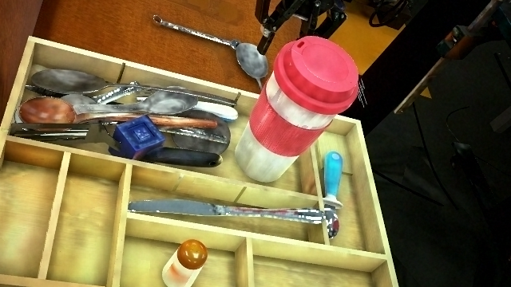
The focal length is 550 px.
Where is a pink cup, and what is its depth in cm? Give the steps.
Position in the image: (276, 120)
Opposite edges: (250, 116), (303, 152)
Span in the image = √((303 − 250)² + (152 − 116)²) = 64 px
Actual span ≈ 7.5 cm
Depth = focal length × actual span ÷ span in the image = 550 × 7.5 ÷ 64 = 64.5 cm
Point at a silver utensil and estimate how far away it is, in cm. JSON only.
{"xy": [166, 127], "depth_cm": 64.6}
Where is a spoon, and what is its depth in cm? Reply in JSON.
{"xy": [170, 105], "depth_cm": 67.6}
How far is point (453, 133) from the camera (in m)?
2.04
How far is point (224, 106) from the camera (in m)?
0.72
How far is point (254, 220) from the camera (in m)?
0.64
